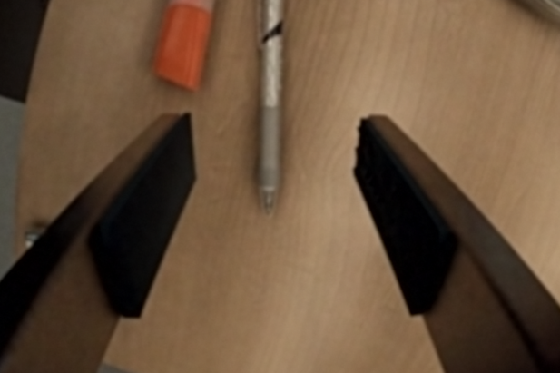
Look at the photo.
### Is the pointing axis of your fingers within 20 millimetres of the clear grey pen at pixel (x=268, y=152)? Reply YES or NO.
NO

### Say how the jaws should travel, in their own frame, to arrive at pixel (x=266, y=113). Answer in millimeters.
4 left, 15 down, 80 forward

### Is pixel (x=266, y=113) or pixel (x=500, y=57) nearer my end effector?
pixel (x=266, y=113)

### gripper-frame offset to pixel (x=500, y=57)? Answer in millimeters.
138 right, 19 up, 99 forward

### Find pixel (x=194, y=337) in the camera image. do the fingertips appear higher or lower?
higher

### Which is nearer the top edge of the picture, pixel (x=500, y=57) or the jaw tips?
pixel (x=500, y=57)

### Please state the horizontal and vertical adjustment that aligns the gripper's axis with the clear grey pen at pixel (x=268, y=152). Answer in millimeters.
3 left, 33 down

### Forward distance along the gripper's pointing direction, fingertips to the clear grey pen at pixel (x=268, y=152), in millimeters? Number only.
75

